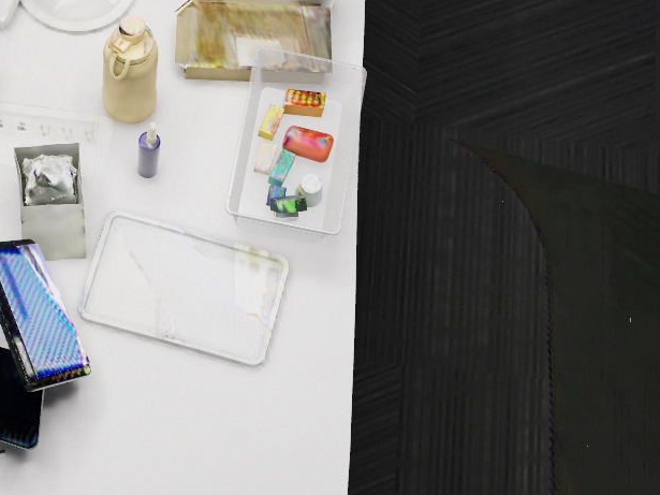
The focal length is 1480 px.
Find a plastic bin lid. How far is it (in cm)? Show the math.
Pixel: (216, 319)
Opposite edges: (91, 262), (277, 314)
Size in the image = √((277 − 91)² + (314 − 262)²) = 193 px
Physical size ≈ 33.2 cm
Distance = focal length × physical size / size in the image = 1480 × 33.2 / 193 = 254.6 cm
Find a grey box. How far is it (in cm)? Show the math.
Pixel: (50, 218)
Opposite edges: (46, 145), (55, 260)
Size in the image = √((55 − 46)² + (260 − 145)²) = 115 px
Physical size ≈ 20.2 cm
Distance = focal length × physical size / size in the image = 1480 × 20.2 / 115 = 260.0 cm
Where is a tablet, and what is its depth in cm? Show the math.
Pixel: (4, 267)
Opposite edges: (30, 449), (33, 240)
Size in the image = √((33 − 30)² + (449 − 240)²) = 209 px
Physical size ≈ 35.5 cm
Distance = focal length × physical size / size in the image = 1480 × 35.5 / 209 = 251.4 cm
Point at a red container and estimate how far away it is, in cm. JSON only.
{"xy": [316, 142], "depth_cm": 263.3}
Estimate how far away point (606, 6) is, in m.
3.799
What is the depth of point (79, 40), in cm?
268.8
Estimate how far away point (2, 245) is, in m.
2.396
